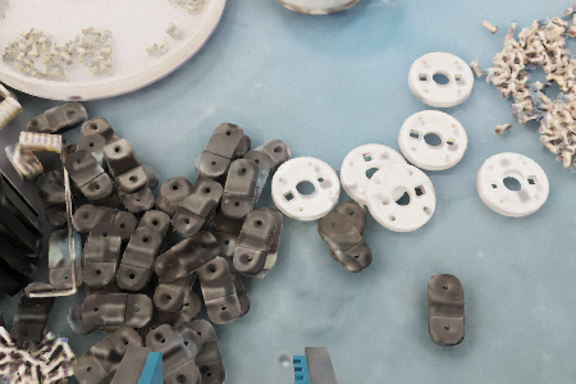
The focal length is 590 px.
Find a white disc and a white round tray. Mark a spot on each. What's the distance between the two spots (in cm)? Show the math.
White disc: pixel (526, 168), depth ≈ 22.1 cm
White round tray: pixel (135, 8), depth ≈ 26.0 cm
Offset in the image plane ≈ 17.1 cm
Depth offset = 26.0 − 22.1 = 3.9 cm
Total distance = √(offset in the image plane² + depth offset²) = √(17.1² + 3.9²) = 17.5 cm
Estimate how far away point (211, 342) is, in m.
0.198
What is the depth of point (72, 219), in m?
0.219
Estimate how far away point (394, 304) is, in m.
0.205
